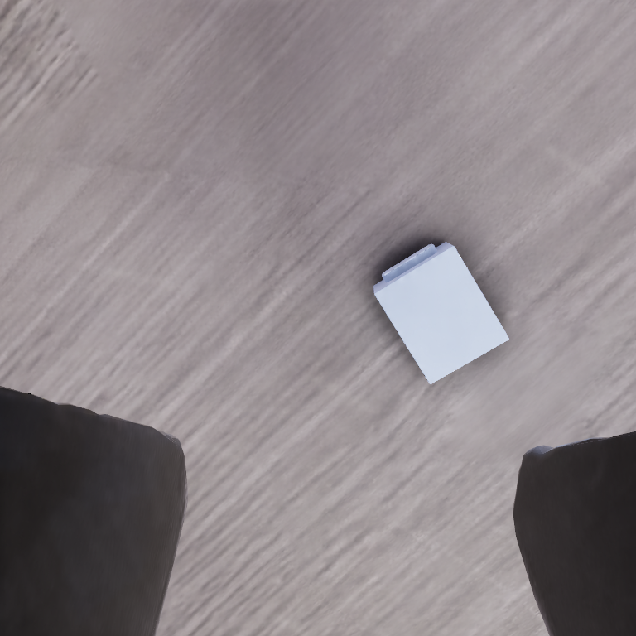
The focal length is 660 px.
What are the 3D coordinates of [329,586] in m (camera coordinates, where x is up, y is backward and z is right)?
(-0.071, -0.173, 0.003)

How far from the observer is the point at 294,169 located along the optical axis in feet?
0.508

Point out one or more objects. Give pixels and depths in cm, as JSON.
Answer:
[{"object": "light blue toy brick", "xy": [421, 315], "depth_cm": 14.4}]

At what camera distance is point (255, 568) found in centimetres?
17.4

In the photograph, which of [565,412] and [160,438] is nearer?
[160,438]

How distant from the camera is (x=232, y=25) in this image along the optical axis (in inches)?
5.91

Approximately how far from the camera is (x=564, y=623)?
65 millimetres

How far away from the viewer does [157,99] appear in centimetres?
15.4

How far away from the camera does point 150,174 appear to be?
157mm

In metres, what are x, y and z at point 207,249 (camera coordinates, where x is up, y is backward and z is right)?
(0.017, -0.160, -0.027)

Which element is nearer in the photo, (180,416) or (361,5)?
(361,5)

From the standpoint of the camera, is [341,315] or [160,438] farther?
[341,315]

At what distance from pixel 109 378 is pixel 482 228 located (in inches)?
3.92

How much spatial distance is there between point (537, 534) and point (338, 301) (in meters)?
0.094

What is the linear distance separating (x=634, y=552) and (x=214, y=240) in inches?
4.91

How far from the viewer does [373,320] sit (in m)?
0.160

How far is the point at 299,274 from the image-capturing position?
15.9 centimetres

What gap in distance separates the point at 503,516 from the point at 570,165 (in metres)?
0.087
